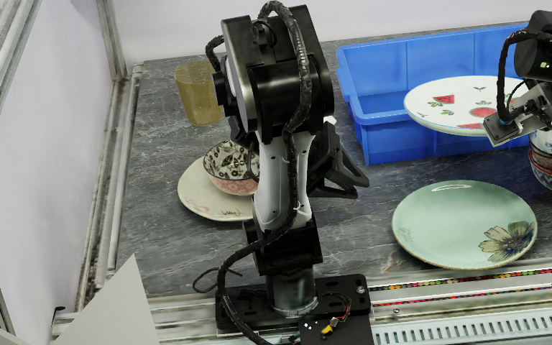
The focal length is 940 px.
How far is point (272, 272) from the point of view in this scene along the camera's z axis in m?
1.16

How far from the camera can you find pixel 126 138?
163.7 cm

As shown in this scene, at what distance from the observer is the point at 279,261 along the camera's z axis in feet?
3.84

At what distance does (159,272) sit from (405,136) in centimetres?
43.8

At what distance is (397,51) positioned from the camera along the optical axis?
1.62 meters

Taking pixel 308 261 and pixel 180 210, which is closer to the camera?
pixel 308 261

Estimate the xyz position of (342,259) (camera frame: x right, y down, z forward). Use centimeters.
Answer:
(9.3, 12.1, 130.8)

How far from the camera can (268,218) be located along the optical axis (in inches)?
43.64

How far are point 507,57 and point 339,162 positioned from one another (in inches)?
21.09

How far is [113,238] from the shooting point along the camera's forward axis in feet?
4.61

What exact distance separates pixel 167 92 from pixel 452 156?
0.56 metres

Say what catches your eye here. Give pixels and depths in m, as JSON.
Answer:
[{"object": "light green plate", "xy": [424, 219], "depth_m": 1.347}, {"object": "orange rimmed bowl", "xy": [540, 177], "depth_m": 1.351}]

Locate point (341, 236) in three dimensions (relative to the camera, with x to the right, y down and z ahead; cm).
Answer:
(9.5, 9.2, 134.9)

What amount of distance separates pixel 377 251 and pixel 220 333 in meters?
0.26

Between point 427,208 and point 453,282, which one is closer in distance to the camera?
point 453,282

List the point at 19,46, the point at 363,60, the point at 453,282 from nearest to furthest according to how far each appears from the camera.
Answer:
the point at 19,46, the point at 453,282, the point at 363,60

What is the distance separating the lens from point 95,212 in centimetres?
151.9

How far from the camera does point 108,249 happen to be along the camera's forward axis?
1.44 m
